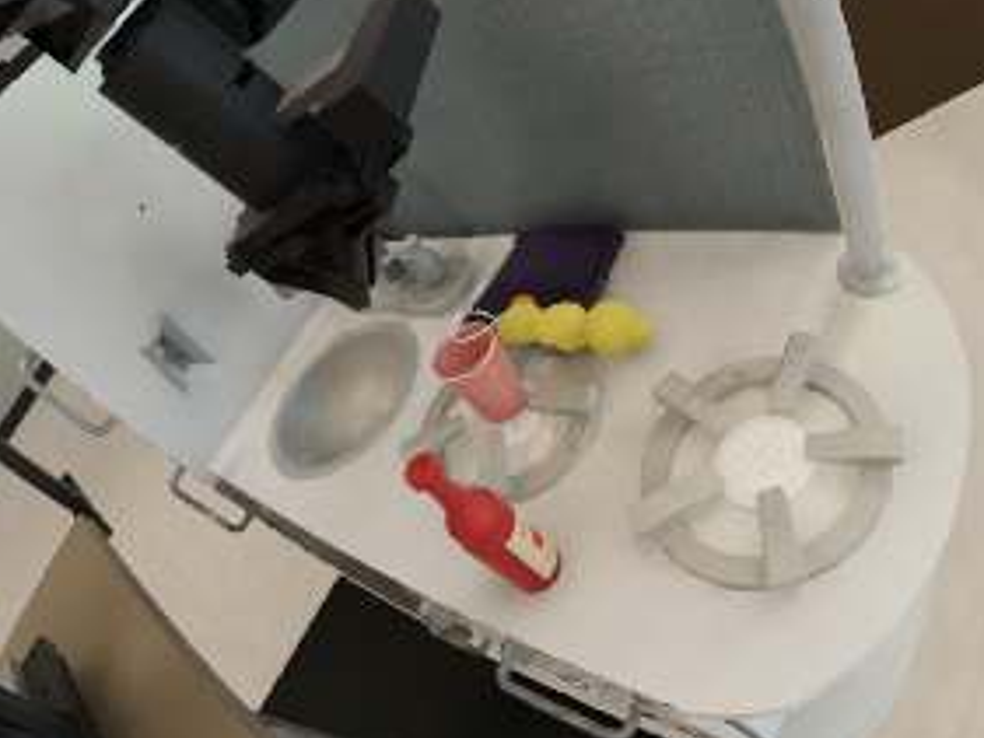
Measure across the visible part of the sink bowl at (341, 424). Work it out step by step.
Real size ~ 16.4 cm
Edges: (275, 468), (413, 330)
Size in pixels = sqrt((413 - 275)**2 + (468 - 330)**2) = 195 px
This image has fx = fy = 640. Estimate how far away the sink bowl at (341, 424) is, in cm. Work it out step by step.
Depth = focal length * real size / size in pixels = 640 * 16.4 / 195 = 53.8 cm
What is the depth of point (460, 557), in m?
0.362
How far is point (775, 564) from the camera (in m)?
0.246
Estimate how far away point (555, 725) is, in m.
0.735
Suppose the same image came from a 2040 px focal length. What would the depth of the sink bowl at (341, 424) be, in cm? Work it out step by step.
Depth = focal length * real size / size in pixels = 2040 * 16.4 / 195 = 171.6 cm
